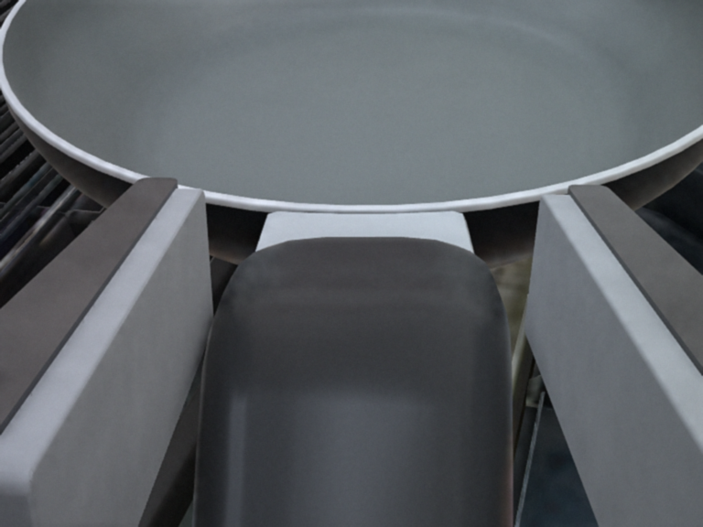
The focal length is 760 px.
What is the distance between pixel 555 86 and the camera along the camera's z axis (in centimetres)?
22.5

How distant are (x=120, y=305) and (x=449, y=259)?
5.0cm

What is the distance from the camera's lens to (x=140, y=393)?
0.06 metres

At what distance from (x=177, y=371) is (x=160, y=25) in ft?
0.63

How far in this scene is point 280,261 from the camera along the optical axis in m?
0.10

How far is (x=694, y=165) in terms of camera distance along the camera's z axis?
0.479ft

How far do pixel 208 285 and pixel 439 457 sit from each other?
0.116 feet

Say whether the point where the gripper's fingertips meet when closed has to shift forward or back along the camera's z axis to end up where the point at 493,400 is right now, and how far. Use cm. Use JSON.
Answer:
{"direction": "back", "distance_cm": 1.7}

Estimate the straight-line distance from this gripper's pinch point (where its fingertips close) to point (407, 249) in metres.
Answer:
0.01

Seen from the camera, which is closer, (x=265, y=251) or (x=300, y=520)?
(x=300, y=520)

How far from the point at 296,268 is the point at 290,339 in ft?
0.07

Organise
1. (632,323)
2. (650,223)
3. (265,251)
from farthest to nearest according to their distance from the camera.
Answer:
(650,223) → (265,251) → (632,323)

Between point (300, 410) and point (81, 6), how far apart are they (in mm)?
188

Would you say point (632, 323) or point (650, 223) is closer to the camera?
point (632, 323)

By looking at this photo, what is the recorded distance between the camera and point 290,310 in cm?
8.0

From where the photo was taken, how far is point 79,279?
61 mm

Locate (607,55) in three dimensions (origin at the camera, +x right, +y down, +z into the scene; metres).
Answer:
(0.076, -0.062, 0.225)

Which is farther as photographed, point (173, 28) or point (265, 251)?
point (173, 28)

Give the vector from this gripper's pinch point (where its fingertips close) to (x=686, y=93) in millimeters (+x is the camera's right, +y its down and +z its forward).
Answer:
(82, -42, 103)

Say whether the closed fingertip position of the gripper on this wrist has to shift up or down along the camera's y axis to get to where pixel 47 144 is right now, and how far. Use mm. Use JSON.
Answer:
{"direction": "up", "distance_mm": 23}

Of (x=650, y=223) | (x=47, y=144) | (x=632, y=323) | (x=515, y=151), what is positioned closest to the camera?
(x=632, y=323)

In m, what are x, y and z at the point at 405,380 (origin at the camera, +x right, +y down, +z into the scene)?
(0.005, 0.011, 0.070)

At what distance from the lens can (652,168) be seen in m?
0.13

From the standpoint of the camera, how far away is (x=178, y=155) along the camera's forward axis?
0.664ft

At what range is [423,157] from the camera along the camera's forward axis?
7.81 inches

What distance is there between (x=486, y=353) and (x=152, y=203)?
0.120 feet

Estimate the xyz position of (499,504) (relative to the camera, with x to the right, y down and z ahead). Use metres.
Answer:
(0.012, 0.020, 0.063)
